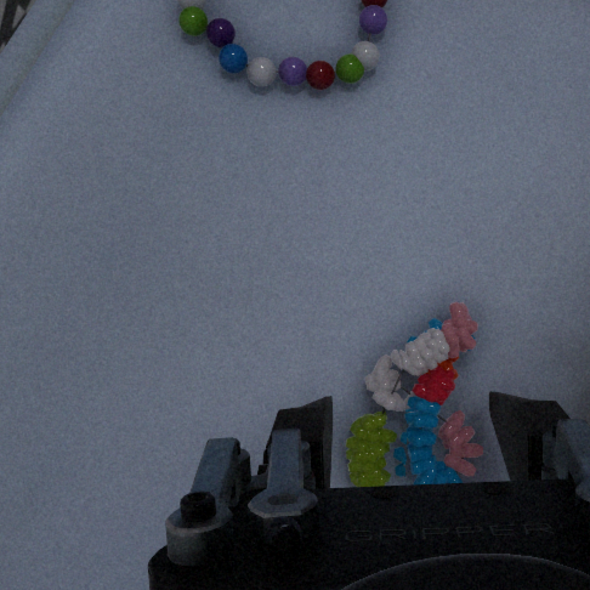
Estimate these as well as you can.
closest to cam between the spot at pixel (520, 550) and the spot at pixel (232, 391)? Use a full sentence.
In this photo, of the spot at pixel (520, 550) and the spot at pixel (232, 391), the one closer to the camera is the spot at pixel (520, 550).
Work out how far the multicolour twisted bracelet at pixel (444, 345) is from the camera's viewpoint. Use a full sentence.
The range from the camera to the multicolour twisted bracelet at pixel (444, 345) is 23 cm.
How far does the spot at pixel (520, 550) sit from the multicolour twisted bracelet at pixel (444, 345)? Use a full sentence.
The multicolour twisted bracelet at pixel (444, 345) and the spot at pixel (520, 550) sit about 12 cm from each other.
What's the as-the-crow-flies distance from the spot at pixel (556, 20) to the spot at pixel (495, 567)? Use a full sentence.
In the real scene, the spot at pixel (556, 20) and the spot at pixel (495, 567) are separated by 22 cm, point to point.
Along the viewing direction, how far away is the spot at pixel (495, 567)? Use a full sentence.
From the viewpoint of this photo, the spot at pixel (495, 567) is 9 cm away.
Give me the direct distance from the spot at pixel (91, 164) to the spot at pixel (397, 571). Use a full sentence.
From the spot at pixel (91, 164) to the spot at pixel (397, 571) it is 20 cm.
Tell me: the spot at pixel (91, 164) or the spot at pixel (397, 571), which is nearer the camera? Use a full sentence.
Between the spot at pixel (397, 571) and the spot at pixel (91, 164), the nearer to the camera turns out to be the spot at pixel (397, 571).
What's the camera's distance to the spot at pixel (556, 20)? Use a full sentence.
Relative to the camera, the spot at pixel (556, 20) sits at a depth of 26 cm.
